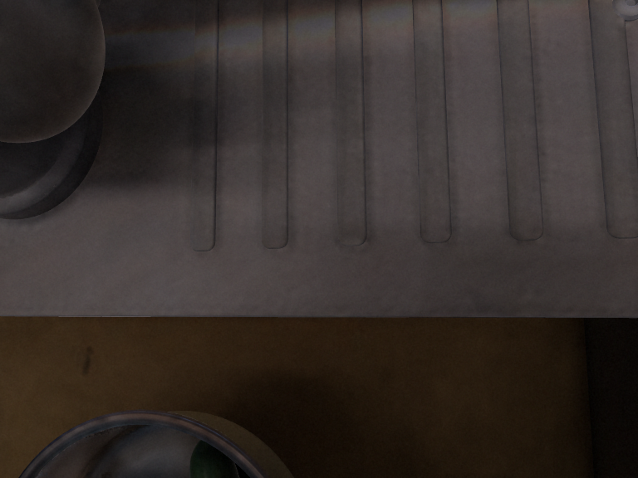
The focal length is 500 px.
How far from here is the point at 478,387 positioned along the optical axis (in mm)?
187

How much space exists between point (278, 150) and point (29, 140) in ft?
0.167

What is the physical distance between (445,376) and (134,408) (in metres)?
0.138

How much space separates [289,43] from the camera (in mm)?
120

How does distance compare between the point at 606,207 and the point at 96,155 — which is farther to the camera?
the point at 96,155

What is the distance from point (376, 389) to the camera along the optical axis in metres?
0.198

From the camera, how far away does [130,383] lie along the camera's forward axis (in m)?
0.227

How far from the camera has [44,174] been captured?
12.4 cm

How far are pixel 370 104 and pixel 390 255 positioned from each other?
0.114 feet

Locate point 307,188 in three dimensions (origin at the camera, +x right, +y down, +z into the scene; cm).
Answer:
(-0.3, -1.2, 11.5)

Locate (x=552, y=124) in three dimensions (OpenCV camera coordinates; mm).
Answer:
(49, -24, 104)

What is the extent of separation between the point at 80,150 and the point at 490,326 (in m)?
0.151

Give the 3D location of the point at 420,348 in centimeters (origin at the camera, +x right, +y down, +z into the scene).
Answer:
(4.0, 4.3, 19.5)

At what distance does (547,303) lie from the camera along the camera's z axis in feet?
0.331

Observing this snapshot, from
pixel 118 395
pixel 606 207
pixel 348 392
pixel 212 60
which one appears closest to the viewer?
pixel 606 207

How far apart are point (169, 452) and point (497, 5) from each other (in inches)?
6.27

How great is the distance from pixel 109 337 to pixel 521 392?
0.180m

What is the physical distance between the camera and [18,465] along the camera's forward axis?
235 millimetres

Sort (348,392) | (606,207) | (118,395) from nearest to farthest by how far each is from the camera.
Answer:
1. (606,207)
2. (348,392)
3. (118,395)

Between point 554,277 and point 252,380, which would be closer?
point 554,277

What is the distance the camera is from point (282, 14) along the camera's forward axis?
0.397 ft

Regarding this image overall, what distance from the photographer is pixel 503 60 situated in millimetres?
107

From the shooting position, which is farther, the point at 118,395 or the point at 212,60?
the point at 118,395
